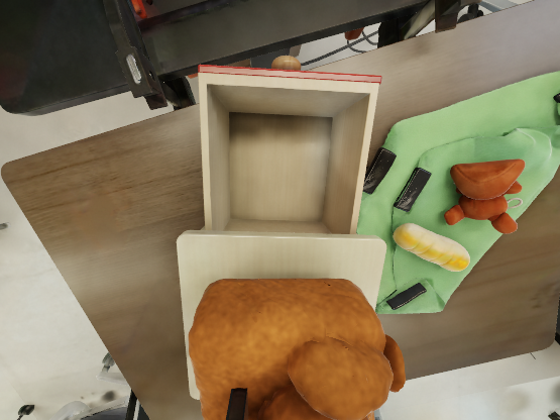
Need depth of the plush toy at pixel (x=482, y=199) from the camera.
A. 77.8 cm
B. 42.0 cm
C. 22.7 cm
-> C. 22.7 cm
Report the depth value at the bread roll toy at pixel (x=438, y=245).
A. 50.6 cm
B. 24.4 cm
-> B. 24.4 cm
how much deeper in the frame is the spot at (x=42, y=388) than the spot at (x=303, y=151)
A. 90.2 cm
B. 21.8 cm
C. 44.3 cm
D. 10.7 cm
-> A. 90.2 cm
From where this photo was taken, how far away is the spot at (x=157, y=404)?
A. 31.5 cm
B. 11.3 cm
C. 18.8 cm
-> A. 31.5 cm
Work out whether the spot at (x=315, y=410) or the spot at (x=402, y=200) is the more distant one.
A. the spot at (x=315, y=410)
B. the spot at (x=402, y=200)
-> B. the spot at (x=402, y=200)
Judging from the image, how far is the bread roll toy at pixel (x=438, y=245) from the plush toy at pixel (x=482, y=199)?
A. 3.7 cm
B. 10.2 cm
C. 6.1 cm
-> C. 6.1 cm
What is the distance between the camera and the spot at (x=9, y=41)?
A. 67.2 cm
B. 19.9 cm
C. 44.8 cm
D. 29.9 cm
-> B. 19.9 cm
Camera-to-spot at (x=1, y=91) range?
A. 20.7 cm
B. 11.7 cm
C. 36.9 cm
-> A. 20.7 cm
